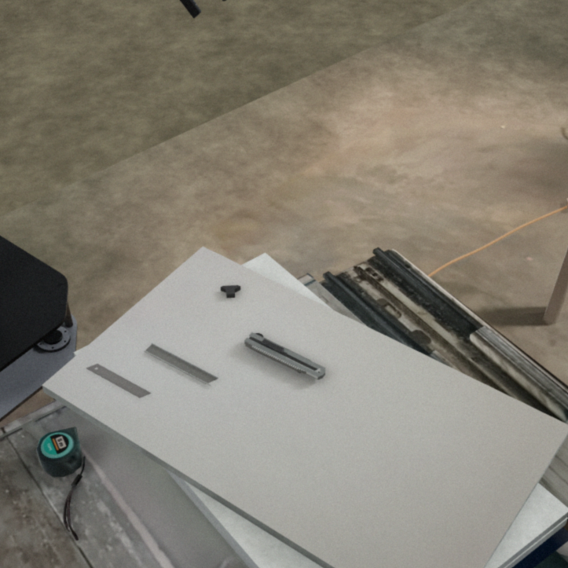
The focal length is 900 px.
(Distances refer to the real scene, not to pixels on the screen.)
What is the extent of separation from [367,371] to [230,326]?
24.4 centimetres

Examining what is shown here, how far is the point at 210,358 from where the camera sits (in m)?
1.457

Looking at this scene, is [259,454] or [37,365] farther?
[37,365]

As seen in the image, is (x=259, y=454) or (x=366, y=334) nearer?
(x=259, y=454)

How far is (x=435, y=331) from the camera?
62.55 inches

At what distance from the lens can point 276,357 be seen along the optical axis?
4.723 ft

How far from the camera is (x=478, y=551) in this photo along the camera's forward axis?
3.962ft

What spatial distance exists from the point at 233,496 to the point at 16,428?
395mm

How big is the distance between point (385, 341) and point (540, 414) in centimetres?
27.0

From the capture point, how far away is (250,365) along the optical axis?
1446 millimetres

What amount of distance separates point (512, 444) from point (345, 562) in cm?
32.1

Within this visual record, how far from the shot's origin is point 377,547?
3.972 ft

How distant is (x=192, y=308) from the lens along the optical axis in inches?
60.64

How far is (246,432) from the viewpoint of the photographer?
4.428 ft

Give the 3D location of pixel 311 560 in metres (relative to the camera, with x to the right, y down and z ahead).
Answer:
(0.037, 0.373, 1.217)

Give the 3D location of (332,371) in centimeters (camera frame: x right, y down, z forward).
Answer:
(7.8, 14.0, 143.7)

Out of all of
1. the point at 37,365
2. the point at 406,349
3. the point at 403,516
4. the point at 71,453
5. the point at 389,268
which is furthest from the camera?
the point at 37,365
